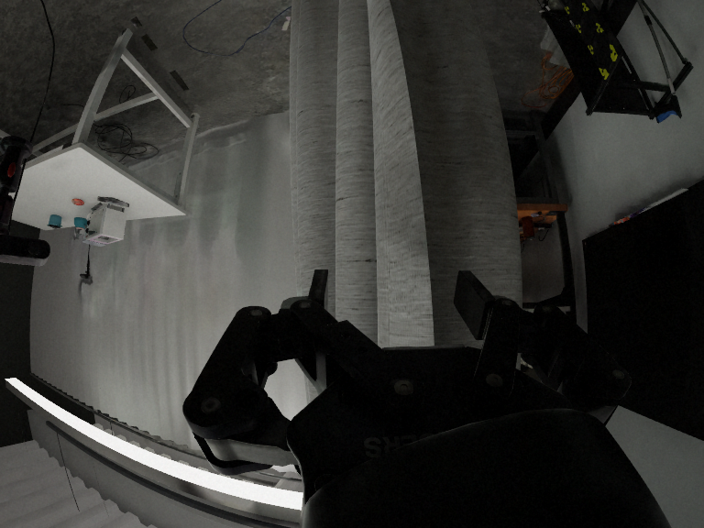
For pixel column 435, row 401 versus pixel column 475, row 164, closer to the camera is pixel column 435, row 401.
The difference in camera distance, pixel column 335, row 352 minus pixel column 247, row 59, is -1338 mm.
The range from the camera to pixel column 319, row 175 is 367 mm.
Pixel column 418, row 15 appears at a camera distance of 304 mm.
